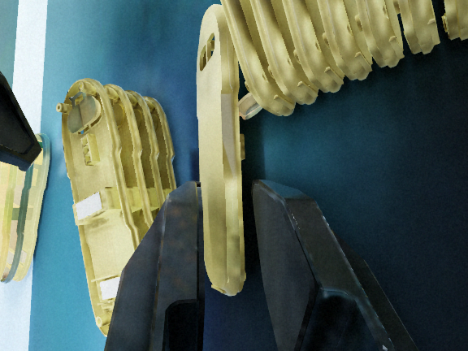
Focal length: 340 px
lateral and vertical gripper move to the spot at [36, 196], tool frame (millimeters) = left by 113, down by 64
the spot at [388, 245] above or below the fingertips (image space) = below
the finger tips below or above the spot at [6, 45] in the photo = below
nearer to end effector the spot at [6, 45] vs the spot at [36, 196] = spot at [36, 196]
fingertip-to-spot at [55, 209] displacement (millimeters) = left by 97, down by 67, forward by 76
